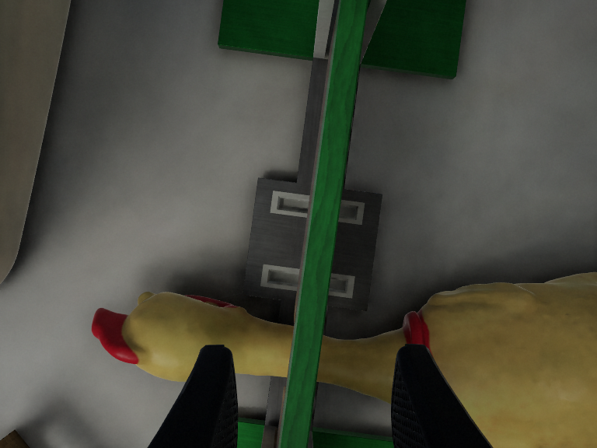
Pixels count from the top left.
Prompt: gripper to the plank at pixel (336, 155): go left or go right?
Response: right

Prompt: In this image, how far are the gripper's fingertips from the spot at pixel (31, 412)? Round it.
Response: roughly 26 cm

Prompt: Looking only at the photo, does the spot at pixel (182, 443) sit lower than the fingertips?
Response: yes

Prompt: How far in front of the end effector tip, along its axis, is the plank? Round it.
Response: roughly 11 cm

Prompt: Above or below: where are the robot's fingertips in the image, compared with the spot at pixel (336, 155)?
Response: below

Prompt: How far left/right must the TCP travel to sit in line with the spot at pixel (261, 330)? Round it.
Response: left by 2 cm

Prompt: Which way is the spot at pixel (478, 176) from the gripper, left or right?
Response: right

